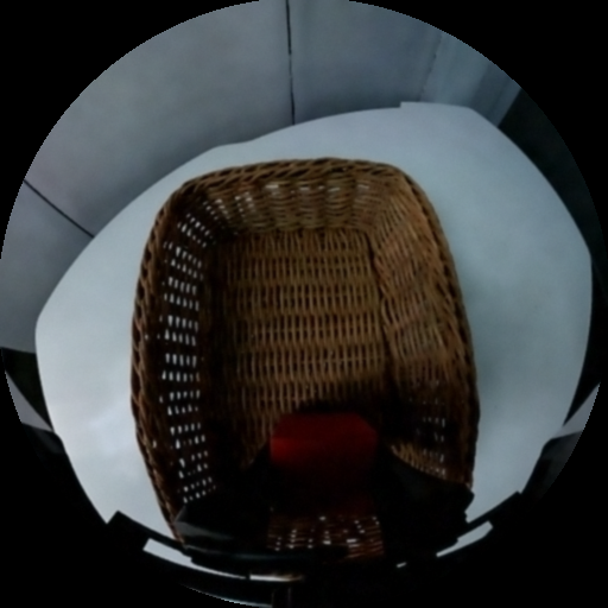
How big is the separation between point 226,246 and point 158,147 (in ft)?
0.710

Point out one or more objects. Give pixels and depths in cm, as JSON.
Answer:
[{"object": "red cube", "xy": [343, 458], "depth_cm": 7.7}, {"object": "brown wicker basket", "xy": [355, 333], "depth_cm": 14.9}]

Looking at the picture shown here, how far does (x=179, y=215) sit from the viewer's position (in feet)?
0.436

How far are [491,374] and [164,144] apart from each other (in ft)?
1.591

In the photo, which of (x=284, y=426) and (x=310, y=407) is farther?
(x=310, y=407)

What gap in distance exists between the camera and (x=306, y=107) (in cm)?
25.8

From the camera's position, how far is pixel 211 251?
0.528ft

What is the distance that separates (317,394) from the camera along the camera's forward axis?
13.9 centimetres

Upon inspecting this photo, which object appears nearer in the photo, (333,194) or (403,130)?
(333,194)

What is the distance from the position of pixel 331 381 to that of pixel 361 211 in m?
0.135

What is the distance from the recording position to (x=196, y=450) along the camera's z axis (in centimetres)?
10.5

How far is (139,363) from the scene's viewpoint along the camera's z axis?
90mm

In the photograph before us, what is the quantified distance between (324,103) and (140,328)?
17.22 inches

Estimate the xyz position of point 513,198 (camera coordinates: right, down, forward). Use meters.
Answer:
(0.387, -0.194, 0.216)

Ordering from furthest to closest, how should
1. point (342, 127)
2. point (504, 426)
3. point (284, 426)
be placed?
point (342, 127)
point (504, 426)
point (284, 426)

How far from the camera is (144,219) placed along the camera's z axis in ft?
0.647

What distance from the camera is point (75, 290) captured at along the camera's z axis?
0.175 meters

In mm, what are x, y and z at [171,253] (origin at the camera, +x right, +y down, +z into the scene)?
(-95, -36, 128)
